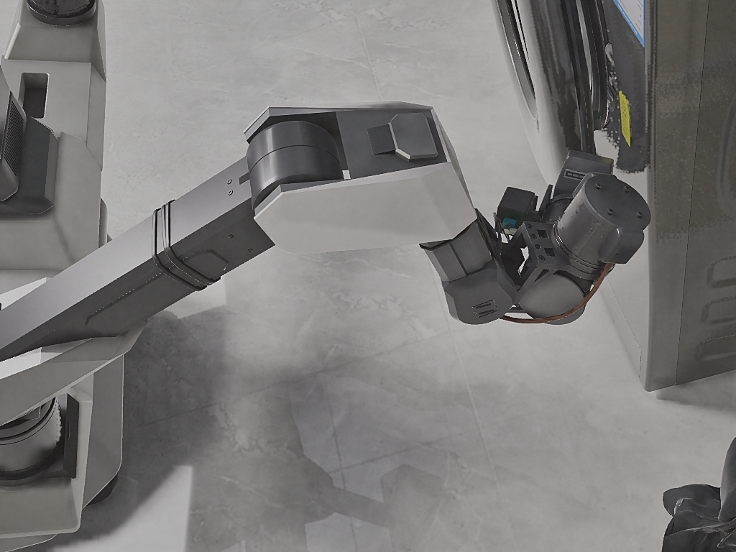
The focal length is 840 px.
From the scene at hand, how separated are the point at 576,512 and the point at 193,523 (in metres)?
0.526

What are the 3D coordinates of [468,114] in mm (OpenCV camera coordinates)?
(180, -287, 1487)

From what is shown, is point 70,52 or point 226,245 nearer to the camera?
point 226,245

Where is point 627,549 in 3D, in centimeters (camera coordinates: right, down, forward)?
(31.4, 33.1, 101.1)

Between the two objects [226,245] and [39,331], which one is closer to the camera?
[226,245]

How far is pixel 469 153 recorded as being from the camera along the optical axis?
1435mm

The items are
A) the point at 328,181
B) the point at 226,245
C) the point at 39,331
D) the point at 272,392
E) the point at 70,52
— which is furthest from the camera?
the point at 272,392

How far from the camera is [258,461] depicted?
120.6 centimetres

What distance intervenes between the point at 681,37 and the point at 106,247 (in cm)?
45.2

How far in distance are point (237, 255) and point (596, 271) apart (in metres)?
0.283

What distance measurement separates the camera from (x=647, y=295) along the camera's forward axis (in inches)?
36.49

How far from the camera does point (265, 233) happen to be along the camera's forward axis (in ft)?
1.836

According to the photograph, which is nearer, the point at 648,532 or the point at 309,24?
the point at 648,532

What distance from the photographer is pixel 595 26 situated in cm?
77.8

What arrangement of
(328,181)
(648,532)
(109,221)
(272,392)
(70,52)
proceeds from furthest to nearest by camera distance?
(109,221)
(272,392)
(70,52)
(648,532)
(328,181)

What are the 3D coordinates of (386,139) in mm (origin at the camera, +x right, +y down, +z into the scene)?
(12, -89, 545)

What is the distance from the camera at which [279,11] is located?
180.3cm

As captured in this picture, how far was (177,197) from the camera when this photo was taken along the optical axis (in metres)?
1.558

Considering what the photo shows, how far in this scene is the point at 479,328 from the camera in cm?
123.6

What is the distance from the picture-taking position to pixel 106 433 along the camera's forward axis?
1.127 meters

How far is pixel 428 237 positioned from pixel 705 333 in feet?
1.878

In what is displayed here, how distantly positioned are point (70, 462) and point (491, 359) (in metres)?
0.633

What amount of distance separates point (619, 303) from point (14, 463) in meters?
0.745
